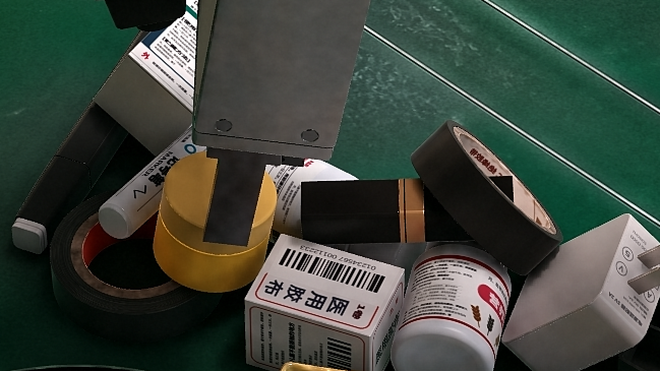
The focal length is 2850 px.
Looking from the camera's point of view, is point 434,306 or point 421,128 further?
point 421,128

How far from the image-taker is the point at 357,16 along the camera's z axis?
0.834 metres

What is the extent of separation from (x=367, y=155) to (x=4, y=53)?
153 millimetres

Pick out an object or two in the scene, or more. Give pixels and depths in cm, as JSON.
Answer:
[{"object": "white charger", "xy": [610, 297], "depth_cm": 96.2}, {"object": "black tape roll", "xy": [493, 228], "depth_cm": 98.4}, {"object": "yellow round jar", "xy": [198, 270], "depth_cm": 100.0}, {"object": "black marker", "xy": [101, 139], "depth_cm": 106.4}, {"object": "black lipstick tube", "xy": [339, 203], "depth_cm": 99.6}]

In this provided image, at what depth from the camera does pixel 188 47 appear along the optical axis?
3.474 ft

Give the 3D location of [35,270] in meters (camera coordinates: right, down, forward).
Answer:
(-0.107, 0.031, 1.039)

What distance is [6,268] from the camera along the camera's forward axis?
1039 millimetres

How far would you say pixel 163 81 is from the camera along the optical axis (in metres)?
1.046

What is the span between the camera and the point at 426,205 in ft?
3.258

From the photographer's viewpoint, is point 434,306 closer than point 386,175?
Yes

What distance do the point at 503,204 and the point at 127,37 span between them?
21.2 cm

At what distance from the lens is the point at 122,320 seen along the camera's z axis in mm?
1005

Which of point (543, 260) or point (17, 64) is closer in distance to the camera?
point (543, 260)

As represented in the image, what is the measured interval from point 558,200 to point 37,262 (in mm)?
195

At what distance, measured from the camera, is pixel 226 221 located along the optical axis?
0.956m

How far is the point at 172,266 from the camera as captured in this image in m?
1.005

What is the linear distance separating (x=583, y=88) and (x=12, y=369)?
25.5 cm

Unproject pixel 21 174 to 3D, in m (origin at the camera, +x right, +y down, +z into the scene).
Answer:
(-0.116, -0.004, 1.073)
